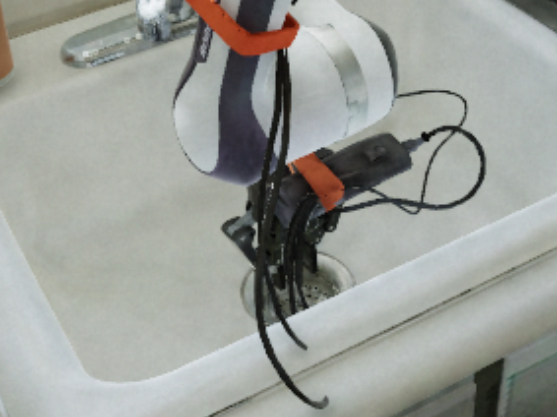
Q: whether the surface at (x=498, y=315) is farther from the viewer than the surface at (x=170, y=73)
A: no
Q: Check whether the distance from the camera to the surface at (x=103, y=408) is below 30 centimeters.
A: no
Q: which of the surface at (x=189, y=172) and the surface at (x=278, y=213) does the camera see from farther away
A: the surface at (x=189, y=172)
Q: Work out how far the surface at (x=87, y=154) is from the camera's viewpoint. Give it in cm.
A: 103.0 centimeters
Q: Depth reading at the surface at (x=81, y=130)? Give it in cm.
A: 101.0 centimeters
